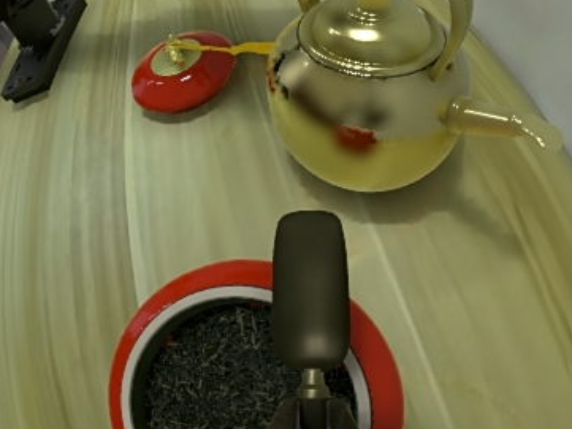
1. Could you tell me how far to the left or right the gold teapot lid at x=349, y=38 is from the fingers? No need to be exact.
Right: 2 cm
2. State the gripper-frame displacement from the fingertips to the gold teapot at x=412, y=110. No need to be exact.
Right: 5 cm / up: 7 cm / forward: 11 cm
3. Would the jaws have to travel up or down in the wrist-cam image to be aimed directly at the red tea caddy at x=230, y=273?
Up
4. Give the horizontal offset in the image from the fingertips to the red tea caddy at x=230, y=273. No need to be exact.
Left: 3 cm
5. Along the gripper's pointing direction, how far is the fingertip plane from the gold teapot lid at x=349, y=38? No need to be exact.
12 cm
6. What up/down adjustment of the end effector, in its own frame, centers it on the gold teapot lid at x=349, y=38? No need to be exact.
Up: 10 cm
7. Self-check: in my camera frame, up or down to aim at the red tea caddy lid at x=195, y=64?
Up
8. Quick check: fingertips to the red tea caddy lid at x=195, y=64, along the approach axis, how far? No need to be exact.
24 cm
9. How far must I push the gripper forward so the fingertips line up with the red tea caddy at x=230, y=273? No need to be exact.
6 cm
